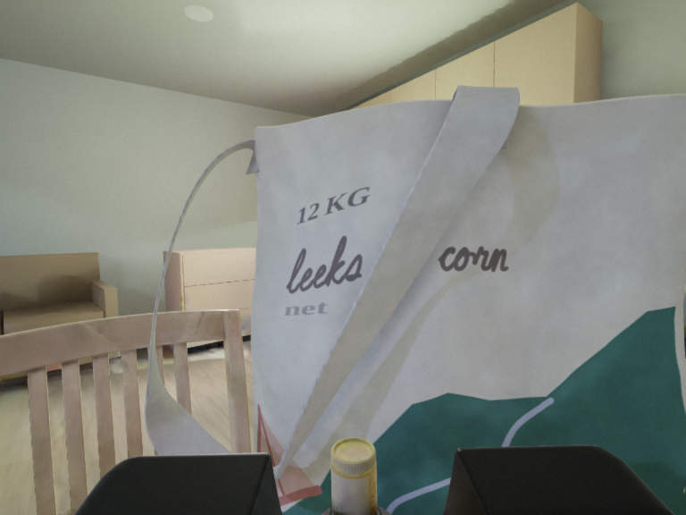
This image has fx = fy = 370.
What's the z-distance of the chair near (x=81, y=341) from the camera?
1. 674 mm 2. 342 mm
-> 1
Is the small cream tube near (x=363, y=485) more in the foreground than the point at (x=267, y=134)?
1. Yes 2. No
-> 1
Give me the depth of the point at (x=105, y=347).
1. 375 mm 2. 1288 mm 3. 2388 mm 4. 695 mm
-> 4
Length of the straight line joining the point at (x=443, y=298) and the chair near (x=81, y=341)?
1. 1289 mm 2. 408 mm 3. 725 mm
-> 3
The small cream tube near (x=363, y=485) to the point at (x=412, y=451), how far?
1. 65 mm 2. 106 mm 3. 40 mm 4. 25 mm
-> 2
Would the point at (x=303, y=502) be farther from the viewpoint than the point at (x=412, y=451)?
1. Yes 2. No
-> 1
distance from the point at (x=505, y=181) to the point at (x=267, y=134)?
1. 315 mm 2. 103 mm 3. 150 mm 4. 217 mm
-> 3
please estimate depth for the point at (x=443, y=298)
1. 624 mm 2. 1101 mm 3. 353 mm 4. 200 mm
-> 4
